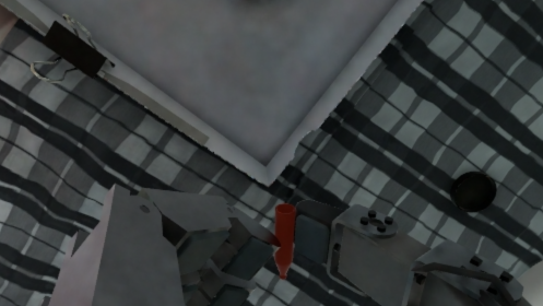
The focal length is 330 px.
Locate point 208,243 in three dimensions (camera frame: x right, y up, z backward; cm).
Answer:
(-2.5, -3.6, -13.1)

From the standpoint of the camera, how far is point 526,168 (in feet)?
0.865

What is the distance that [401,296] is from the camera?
0.137m

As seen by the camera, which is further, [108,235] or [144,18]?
[144,18]

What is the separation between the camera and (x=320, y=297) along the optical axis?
0.907 feet

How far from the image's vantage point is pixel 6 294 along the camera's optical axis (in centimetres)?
25.8

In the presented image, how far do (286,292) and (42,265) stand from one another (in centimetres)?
19.7

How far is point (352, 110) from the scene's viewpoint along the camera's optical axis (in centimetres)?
23.3

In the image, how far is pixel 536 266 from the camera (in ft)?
0.995

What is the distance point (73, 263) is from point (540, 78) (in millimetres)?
297

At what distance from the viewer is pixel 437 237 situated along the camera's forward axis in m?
0.273

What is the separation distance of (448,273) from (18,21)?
26.9 cm

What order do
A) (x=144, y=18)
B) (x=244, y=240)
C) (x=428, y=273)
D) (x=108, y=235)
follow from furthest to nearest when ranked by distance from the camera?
(x=144, y=18), (x=244, y=240), (x=428, y=273), (x=108, y=235)

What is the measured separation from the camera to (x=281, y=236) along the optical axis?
0.178 metres

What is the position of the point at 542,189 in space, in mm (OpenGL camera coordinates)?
(215, -29, -267)

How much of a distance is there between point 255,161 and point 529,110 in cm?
20.4

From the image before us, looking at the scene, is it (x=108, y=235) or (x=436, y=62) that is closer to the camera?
(x=108, y=235)
